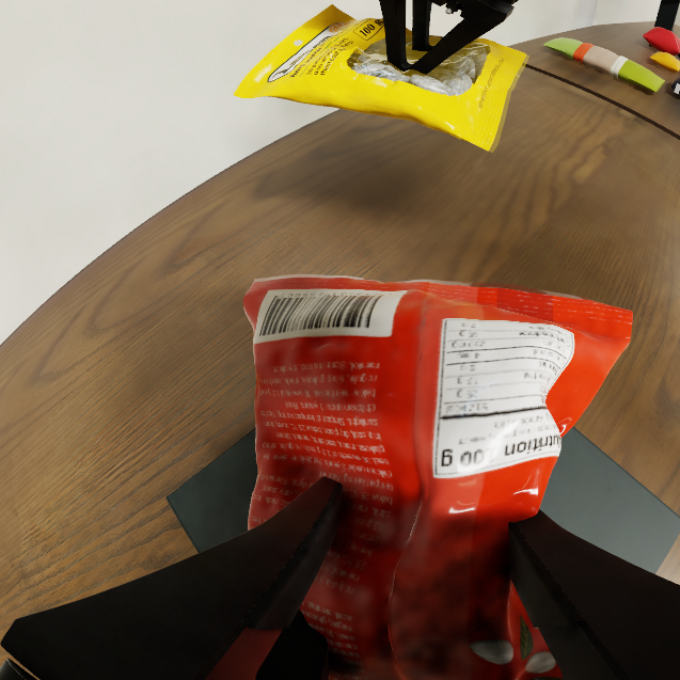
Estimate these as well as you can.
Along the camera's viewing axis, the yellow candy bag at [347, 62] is 0.173 metres out.
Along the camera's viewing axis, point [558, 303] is 0.087 metres out.
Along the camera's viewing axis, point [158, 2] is 0.292 metres out.
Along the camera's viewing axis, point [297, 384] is 0.089 metres out.
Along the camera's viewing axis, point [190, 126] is 0.443 metres out.
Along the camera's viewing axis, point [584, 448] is 0.161 metres out.
